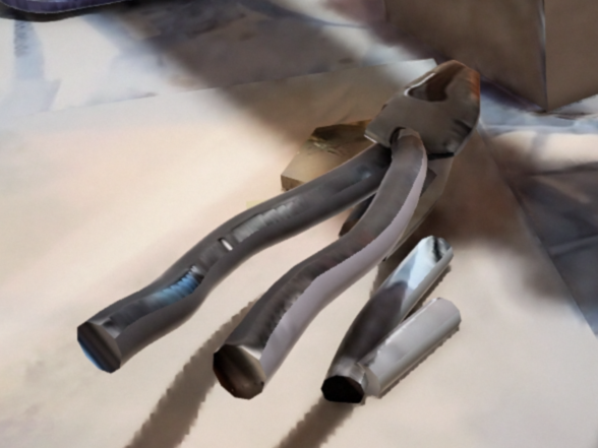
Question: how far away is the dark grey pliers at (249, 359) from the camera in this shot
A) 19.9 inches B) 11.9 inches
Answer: B

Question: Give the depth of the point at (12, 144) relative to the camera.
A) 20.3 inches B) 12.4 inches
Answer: A

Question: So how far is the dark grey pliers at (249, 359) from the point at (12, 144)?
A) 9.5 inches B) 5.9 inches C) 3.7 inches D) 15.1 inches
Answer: A

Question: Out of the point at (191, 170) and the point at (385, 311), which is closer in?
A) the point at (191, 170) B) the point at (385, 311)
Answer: B

